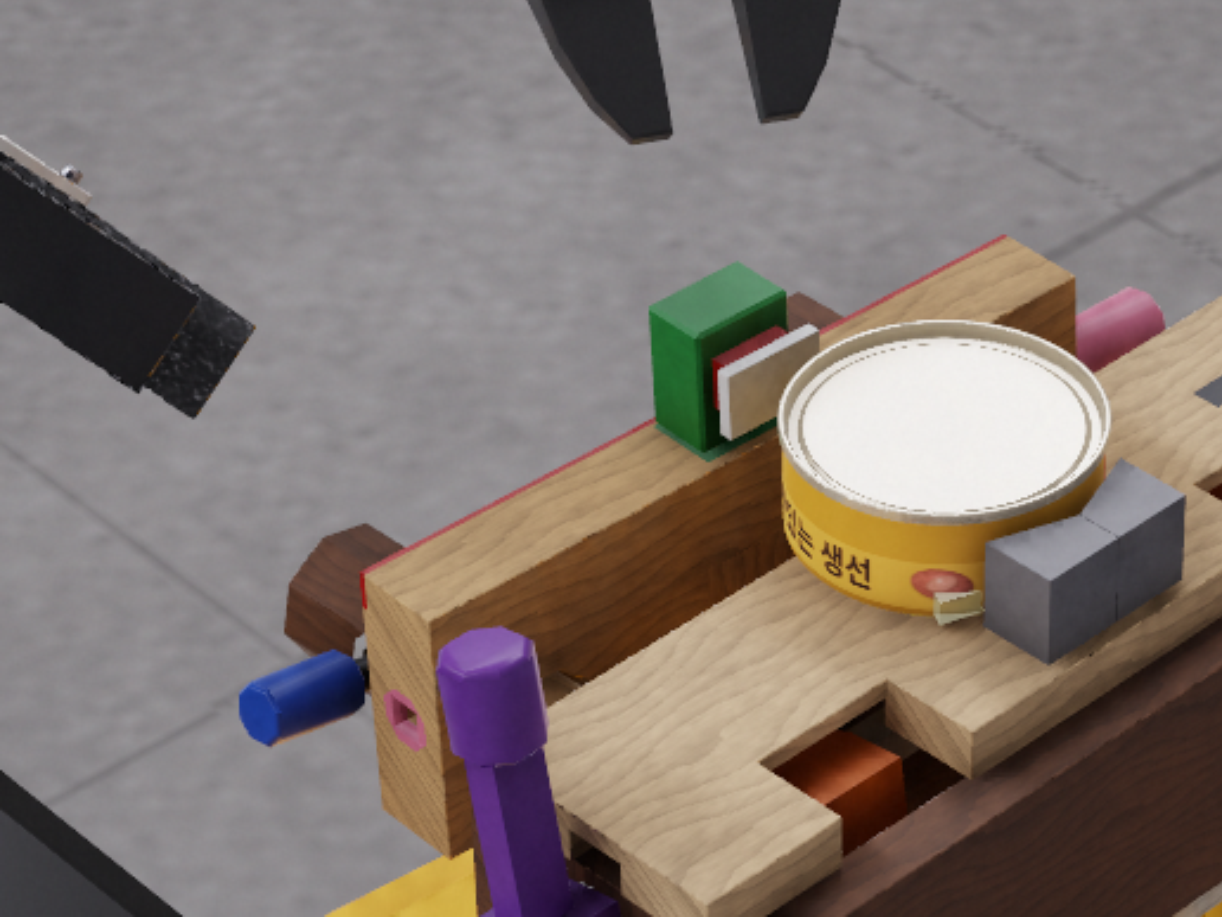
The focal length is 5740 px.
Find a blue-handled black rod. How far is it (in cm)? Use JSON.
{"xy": [294, 714], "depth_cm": 132.2}
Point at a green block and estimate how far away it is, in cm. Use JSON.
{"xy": [709, 401], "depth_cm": 133.2}
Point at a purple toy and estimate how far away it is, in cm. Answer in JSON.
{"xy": [519, 873], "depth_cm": 121.0}
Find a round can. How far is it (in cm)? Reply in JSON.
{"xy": [950, 460], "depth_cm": 127.8}
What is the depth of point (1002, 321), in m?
1.383
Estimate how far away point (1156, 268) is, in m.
3.203
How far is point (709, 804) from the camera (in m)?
1.227
